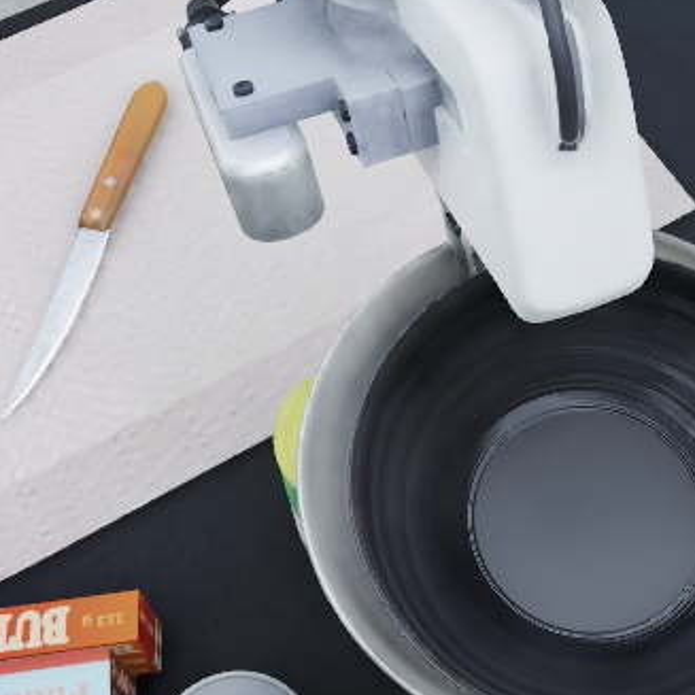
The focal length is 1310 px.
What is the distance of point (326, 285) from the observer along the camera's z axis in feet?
2.260

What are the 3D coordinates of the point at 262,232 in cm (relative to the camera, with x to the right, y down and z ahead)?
(-2.2, -3.0, 34.5)

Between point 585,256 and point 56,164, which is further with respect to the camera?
point 56,164

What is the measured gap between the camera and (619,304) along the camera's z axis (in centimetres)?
39.5

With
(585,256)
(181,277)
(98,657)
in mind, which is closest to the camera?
(585,256)

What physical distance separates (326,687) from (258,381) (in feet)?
0.514

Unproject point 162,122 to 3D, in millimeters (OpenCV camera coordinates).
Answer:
(-104, -127, 746)

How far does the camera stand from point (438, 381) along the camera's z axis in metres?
0.394

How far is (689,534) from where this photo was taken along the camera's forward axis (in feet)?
1.268

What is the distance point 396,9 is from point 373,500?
0.135 metres

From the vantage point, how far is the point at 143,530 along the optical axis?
637mm

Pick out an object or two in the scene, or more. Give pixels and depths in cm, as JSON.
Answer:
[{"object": "butter box", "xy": [26, 634], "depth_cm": 56.3}, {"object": "knife", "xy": [147, 122], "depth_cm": 73.5}, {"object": "black round container", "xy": [632, 549], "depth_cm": 38.6}]

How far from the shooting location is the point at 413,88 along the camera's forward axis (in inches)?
12.98

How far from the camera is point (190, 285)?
2.281ft

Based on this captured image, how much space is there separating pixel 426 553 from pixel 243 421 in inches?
11.29

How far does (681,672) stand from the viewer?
1.175ft

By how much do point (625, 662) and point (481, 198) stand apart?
0.144 m

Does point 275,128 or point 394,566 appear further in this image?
point 394,566
